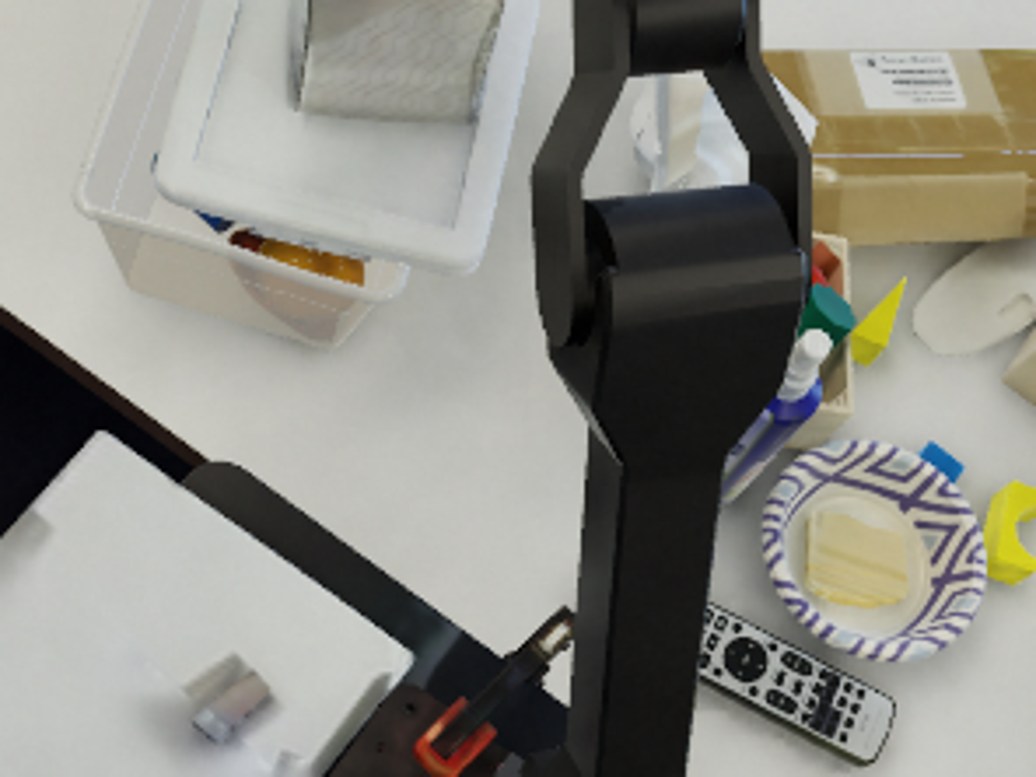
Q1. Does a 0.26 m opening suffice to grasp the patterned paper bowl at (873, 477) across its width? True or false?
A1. True

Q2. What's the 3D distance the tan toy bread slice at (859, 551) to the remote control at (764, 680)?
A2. 0.120 m

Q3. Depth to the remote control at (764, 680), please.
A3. 1.017 m

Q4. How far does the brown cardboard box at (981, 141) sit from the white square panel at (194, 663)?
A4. 0.692 m

